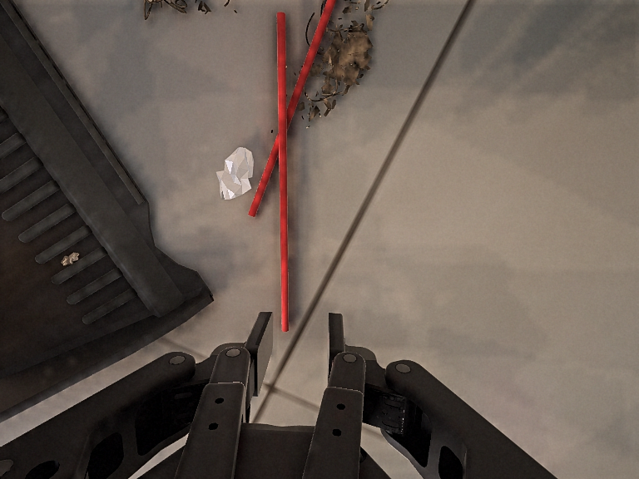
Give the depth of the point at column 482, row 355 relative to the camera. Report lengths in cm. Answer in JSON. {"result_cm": 24.9}
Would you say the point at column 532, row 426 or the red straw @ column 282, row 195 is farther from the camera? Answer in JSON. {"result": "point at column 532, row 426"}
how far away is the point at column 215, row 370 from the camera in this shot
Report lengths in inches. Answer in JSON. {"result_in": 4.2}
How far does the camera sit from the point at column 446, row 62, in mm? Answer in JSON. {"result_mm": 208}
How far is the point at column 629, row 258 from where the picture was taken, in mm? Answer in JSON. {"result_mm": 232}
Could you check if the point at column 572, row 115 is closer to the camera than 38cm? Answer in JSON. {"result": true}
